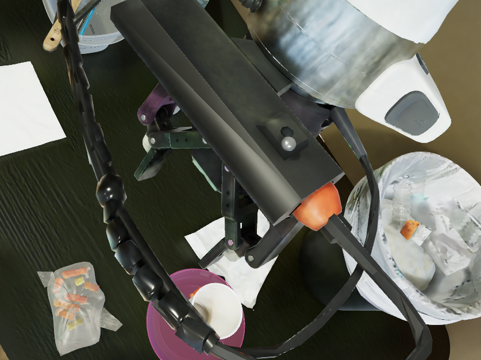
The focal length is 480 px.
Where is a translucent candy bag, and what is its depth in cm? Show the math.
Position in the image: (76, 314)
Opposite edges: (71, 264), (92, 344)
Apparent span = sqrt((92 - 71)**2 + (344 - 264)**2) = 83 px
Physical span ~ 13.5 cm
Depth = focal length * physical span / apparent span = 480 * 13.5 / 83 = 78.1 cm
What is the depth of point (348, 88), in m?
0.248
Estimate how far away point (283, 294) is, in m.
0.946
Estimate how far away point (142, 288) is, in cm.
19.3
